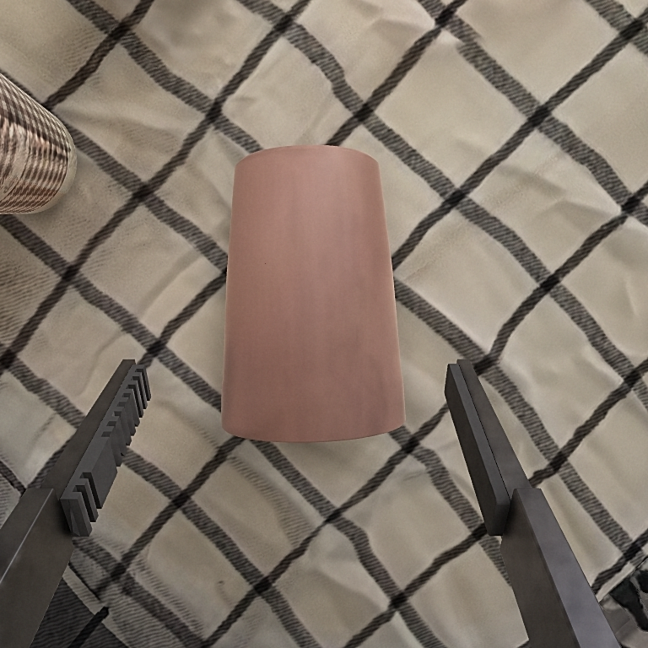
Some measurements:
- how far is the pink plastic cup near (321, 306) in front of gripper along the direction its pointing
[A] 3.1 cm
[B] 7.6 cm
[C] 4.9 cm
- A
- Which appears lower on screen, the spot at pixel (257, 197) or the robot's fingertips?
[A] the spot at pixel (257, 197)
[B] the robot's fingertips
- B
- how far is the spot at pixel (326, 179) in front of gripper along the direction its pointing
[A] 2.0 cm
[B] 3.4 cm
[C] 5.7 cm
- C
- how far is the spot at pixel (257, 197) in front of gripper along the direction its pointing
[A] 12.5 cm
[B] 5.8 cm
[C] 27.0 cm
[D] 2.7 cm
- B
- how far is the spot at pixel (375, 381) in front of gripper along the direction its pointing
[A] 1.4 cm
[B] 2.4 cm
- B
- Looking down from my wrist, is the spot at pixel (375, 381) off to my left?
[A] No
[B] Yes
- A
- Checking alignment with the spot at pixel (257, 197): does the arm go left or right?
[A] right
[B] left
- B
